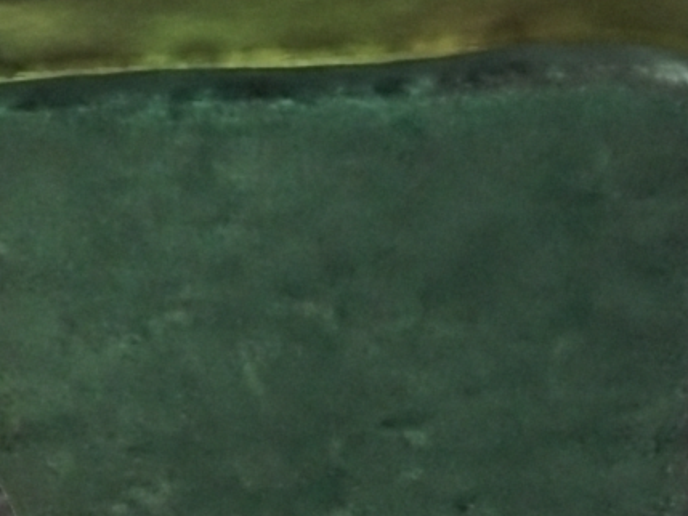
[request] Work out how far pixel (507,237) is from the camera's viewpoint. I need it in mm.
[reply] 153 mm
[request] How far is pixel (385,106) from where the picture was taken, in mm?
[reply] 147 mm
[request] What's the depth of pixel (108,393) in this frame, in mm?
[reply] 167 mm
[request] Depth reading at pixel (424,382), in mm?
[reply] 162 mm
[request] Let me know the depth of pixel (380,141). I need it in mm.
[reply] 149 mm
